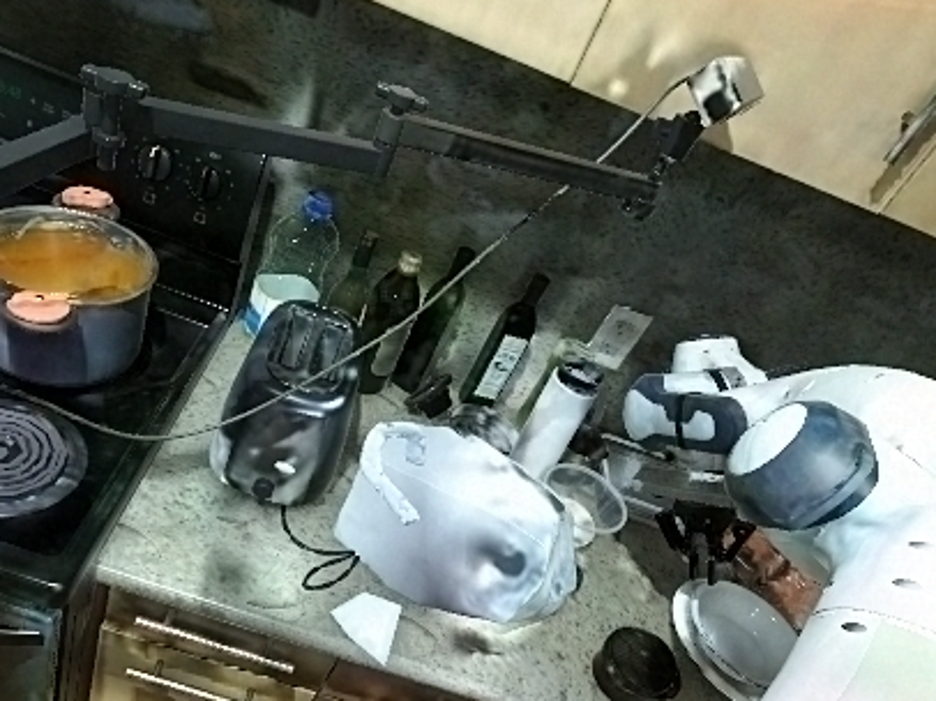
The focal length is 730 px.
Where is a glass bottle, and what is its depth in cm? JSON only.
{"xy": [485, 390], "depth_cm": 126.5}
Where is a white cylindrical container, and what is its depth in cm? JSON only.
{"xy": [559, 402], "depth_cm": 107.3}
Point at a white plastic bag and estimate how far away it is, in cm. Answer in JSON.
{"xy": [464, 549], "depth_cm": 88.6}
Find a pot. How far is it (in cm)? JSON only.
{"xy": [79, 344], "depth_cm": 89.5}
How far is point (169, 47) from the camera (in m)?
1.054
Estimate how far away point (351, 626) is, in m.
0.865
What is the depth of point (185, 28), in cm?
103.6
